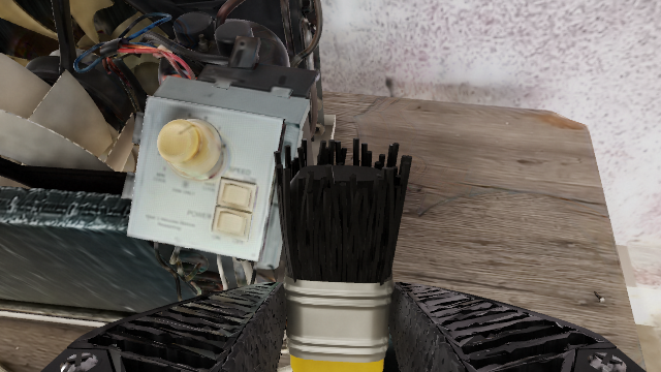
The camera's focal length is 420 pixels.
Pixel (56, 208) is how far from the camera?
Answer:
It's about 27.6 cm away.
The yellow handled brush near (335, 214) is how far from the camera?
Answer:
It's about 8.7 cm away.
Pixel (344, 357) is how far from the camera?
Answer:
It's about 10.9 cm away.
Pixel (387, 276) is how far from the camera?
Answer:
It's about 10.0 cm away.
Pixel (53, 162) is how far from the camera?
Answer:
It's about 33.6 cm away.
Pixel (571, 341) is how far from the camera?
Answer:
It's about 6.8 cm away.
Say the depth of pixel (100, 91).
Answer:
It's about 42.8 cm away.
